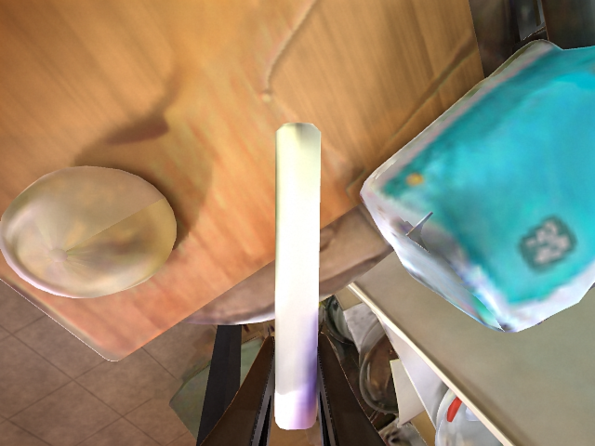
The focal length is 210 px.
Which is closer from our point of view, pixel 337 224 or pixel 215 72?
pixel 215 72

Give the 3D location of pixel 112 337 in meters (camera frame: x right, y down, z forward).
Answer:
(-0.117, 0.073, 0.136)

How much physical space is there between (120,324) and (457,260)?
194 millimetres

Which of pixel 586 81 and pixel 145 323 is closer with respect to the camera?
pixel 586 81

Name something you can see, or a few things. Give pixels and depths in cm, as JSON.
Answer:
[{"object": "onion", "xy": [120, 247], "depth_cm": 9.3}, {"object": "long white strip", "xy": [290, 255], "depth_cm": 6.7}]

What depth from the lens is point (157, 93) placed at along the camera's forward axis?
111 mm

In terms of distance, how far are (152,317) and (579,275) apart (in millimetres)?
217

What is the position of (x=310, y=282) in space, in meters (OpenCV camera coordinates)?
(0.004, 0.019, 0.071)

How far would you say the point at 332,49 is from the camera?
12.4 cm

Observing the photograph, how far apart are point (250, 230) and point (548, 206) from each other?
0.14 metres

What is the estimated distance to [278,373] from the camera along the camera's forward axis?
0.08 metres

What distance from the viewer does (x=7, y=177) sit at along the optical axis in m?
0.10

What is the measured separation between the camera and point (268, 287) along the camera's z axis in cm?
16.5

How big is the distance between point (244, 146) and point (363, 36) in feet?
0.31

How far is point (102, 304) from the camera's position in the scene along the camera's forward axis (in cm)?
12.9

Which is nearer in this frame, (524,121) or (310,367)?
(310,367)

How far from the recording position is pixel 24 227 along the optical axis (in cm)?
8.2

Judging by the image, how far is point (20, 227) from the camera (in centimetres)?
8.2
